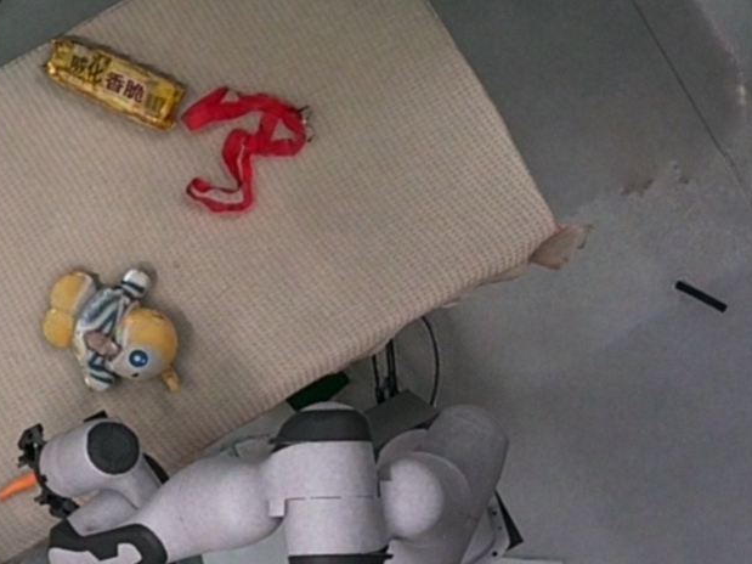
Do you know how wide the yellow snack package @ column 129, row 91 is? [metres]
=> 0.07 m wide.
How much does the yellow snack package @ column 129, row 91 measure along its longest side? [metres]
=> About 0.19 m.
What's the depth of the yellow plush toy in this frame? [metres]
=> I'd estimate 3.25 m.
